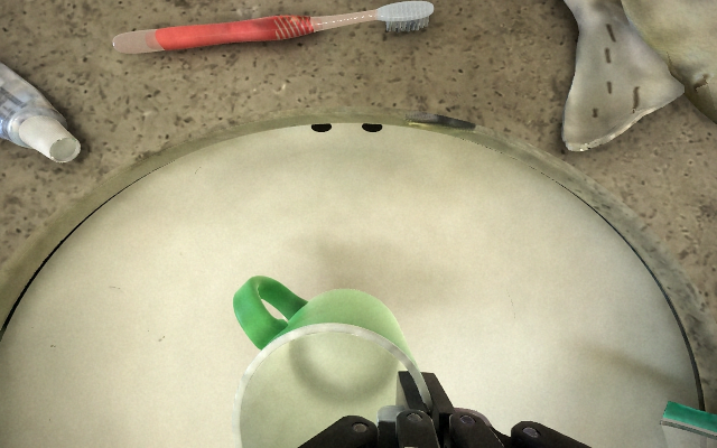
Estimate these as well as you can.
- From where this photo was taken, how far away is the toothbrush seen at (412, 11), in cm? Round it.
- 20 centimeters
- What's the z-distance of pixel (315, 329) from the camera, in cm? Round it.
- 13 centimeters
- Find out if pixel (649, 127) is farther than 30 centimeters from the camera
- No
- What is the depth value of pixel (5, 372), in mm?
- 216 millimeters
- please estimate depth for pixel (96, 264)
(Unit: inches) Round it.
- 10 inches
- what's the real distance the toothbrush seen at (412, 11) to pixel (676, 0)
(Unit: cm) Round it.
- 13 centimeters
